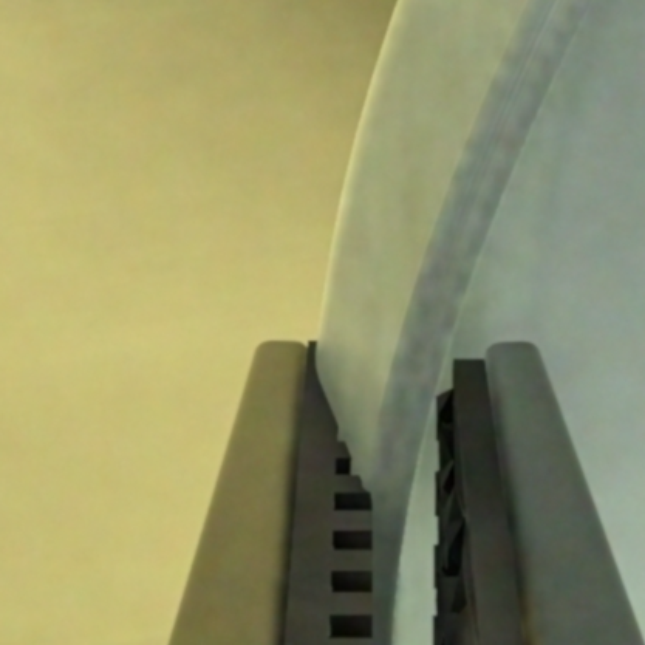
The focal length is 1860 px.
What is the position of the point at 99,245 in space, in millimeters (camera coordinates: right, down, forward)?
(-32, -11, 271)

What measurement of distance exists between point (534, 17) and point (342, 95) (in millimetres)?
177

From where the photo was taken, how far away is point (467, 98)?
0.088 metres

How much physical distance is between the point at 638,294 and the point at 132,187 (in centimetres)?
13.9

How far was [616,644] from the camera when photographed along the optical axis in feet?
0.275

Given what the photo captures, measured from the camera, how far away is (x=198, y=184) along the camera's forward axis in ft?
0.873

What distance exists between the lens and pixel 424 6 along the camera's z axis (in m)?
0.096

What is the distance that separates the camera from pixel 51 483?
0.304 m

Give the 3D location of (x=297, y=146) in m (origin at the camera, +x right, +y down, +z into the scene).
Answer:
(-0.003, -0.025, 0.264)

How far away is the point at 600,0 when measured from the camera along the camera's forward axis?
118mm

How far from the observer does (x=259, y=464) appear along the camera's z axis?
10.1cm

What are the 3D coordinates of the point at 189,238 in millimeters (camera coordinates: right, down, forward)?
(-19, -12, 273)

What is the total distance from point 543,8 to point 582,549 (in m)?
0.027

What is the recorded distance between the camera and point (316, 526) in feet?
0.308

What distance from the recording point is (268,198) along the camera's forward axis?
0.885 ft
